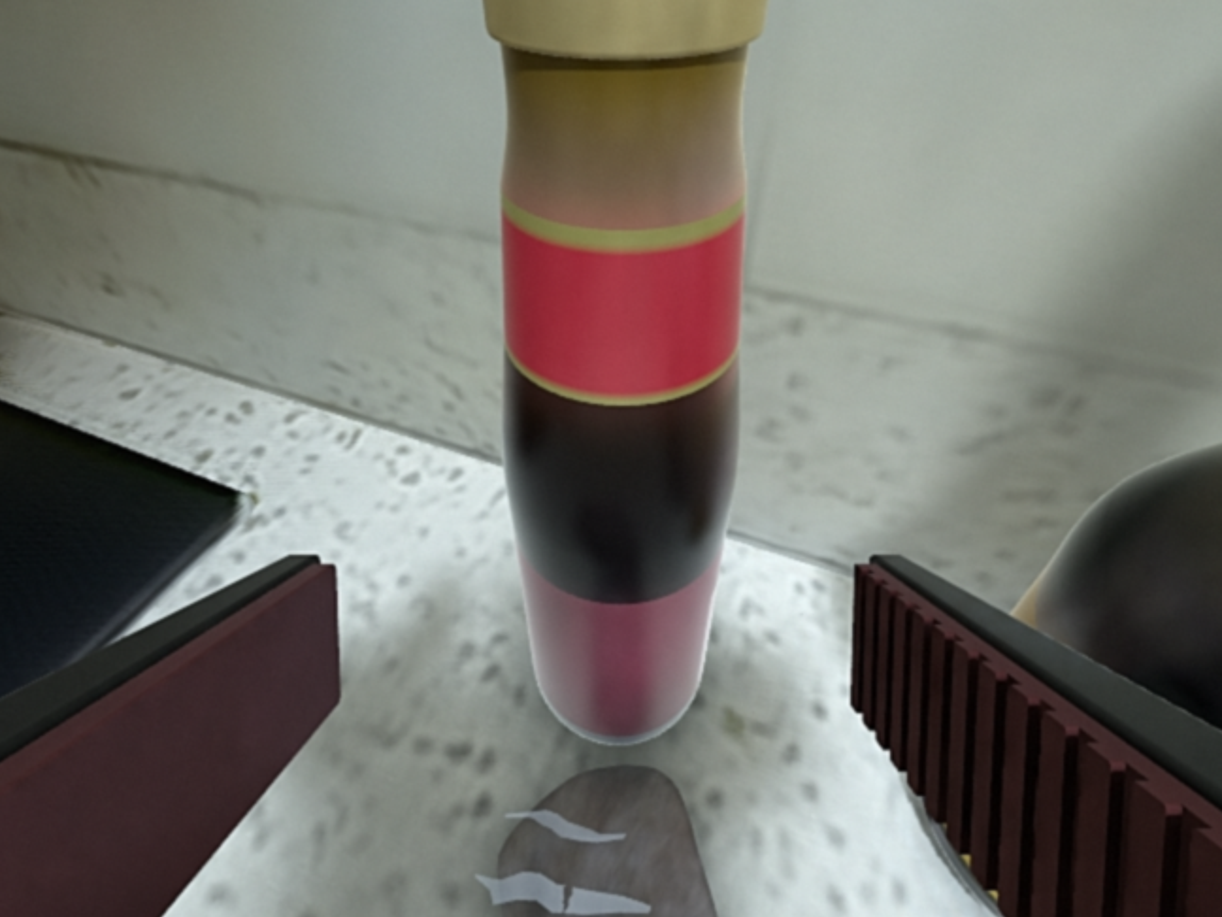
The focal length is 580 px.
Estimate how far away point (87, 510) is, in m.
0.23
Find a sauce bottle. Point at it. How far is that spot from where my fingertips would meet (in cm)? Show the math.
Where the fingertips would meet: at (595, 614), depth ≈ 9.4 cm
Sauce bottle: at (591, 214), depth ≈ 7.0 cm
Ahead = object depth - fingertip depth = 7.0 - 9.4 = -2.4 cm
Right of the fingertips ≈ 0.0 cm
Down from the fingertips ≈ -5.6 cm
Straight-line distance = sqrt(ahead^2 + right^2 + down^2) = sqrt((-2.4)^2 + 0.0^2 + (-5.6)^2) = 6.1 cm
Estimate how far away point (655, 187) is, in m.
0.07
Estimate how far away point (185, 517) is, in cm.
22.8
